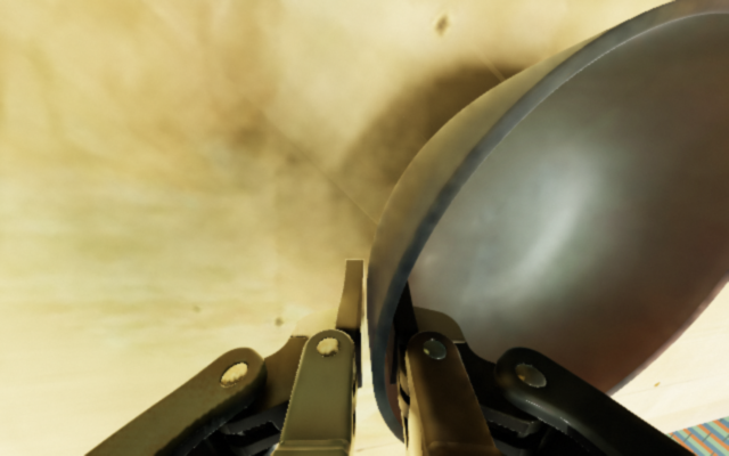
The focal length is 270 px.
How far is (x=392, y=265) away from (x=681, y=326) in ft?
0.54

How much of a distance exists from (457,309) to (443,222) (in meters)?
0.06

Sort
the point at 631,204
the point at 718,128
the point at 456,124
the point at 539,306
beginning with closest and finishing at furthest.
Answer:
the point at 456,124 < the point at 718,128 < the point at 631,204 < the point at 539,306

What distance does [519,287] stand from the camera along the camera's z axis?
16.6 cm

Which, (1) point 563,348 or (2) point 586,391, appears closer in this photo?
(2) point 586,391

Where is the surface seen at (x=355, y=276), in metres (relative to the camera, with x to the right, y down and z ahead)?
(-0.003, 0.016, 0.089)

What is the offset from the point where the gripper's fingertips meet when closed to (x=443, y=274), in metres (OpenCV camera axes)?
(0.041, 0.005, 0.045)

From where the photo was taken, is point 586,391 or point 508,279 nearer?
point 586,391

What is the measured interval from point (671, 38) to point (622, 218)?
10.2 cm

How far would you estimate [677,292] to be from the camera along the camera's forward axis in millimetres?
129

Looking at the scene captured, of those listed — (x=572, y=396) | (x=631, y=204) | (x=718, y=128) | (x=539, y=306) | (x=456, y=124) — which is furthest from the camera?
(x=539, y=306)

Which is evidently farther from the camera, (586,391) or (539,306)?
(539,306)

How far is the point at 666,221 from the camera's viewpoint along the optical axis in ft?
0.42

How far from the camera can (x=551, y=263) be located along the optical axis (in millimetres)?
163

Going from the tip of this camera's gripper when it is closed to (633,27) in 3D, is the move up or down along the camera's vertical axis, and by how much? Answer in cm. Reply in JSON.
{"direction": "up", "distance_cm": 5.9}

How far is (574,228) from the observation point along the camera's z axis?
0.505 ft

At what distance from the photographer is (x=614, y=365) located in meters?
0.14

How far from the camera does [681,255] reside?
0.417 feet

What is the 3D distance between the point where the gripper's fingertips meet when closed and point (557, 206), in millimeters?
120

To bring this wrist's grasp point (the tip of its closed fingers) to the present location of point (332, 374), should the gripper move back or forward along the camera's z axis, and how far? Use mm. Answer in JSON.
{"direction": "back", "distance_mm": 51}

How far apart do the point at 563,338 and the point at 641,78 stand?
0.13 m

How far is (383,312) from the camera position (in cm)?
6.2

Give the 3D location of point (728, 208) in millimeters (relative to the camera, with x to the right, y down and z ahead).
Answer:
(152, -8, 111)

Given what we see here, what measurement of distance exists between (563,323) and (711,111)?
116 millimetres

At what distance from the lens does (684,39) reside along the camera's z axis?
69 millimetres

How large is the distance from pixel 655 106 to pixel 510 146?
1.93 inches

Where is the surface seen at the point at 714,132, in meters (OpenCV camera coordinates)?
(0.131, -0.036, 0.099)
